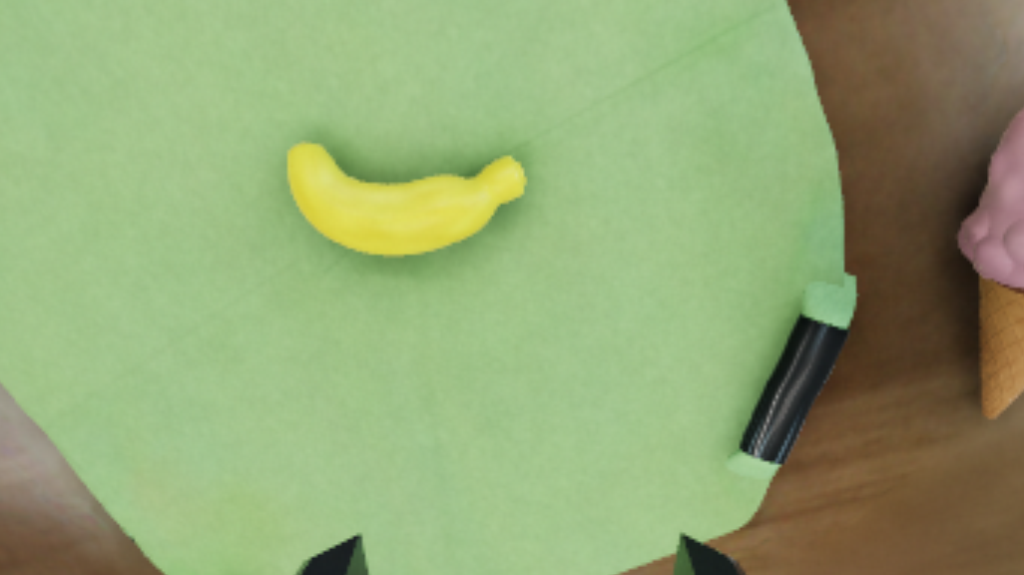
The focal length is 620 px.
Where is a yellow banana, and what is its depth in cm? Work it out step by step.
Pixel: (336, 202)
Opposite edges: (293, 195), (496, 208)
Span in pixels = sqrt((496 - 293)^2 + (208 - 195)^2) = 203 px
Real span ≈ 6.1 cm
Depth = focal length * real span / span in pixels = 620 * 6.1 / 203 = 18.6 cm
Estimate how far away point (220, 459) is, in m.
0.241
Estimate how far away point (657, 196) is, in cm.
19.2
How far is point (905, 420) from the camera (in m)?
0.212
